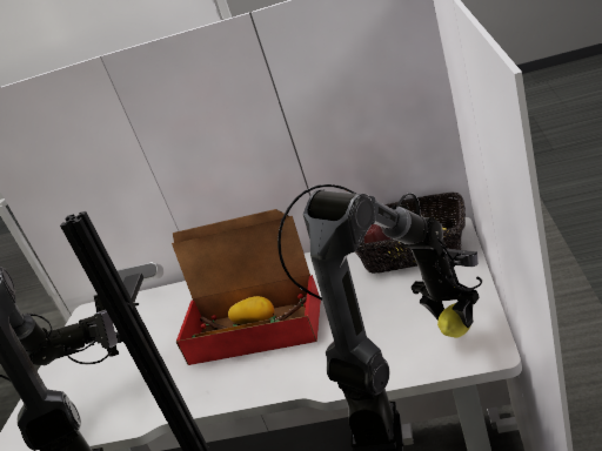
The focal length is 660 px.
> Say the depth of the spot at pixel [309, 410].
(1) 4.59 m (2) 1.50 m (3) 2.17 m (4) 3.16 m
3
> I'd like the distance from the camera to the mango at pixel [247, 311].
(1) 3.14 m (2) 1.59 m
2
> The spot at pixel [575, 347] — depth?
(1) 4.26 m (2) 2.27 m (3) 1.21 m
2
> Which object lies further away from the lens, the spot at pixel [215, 347] or the yellow lemon at pixel [452, 324]?
(1) the yellow lemon at pixel [452, 324] (2) the spot at pixel [215, 347]
2
> what's the real distance the yellow lemon at pixel [452, 324] to the mango at pixel [247, 311]
(1) 0.51 m (2) 3.85 m (3) 1.01 m (4) 1.97 m
1
> what depth is the spot at pixel [194, 35] at
(1) 6.72 m (2) 1.58 m (3) 0.76 m (4) 3.26 m
2
> What's the z-distance of the spot at pixel [432, 231] from the camera?
(1) 2.24 m (2) 1.20 m
2
> Estimate the real-world distance between the spot at pixel [575, 347] and the spot at pixel [432, 231].
(1) 1.34 m (2) 2.53 m
1
